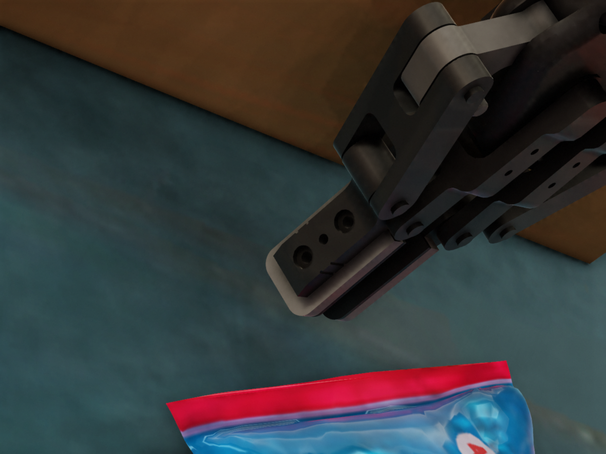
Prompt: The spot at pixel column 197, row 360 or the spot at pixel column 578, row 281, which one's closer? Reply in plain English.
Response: The spot at pixel column 197, row 360 is closer.

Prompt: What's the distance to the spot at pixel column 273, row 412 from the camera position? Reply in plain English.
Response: It's about 56.0 cm away.

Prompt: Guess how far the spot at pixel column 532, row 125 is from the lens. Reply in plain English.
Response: Estimated at 52.8 cm.

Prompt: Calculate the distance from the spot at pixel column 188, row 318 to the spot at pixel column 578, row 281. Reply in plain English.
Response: That's roughly 17.8 cm.

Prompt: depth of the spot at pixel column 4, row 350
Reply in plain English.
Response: 55.0 cm from the camera.

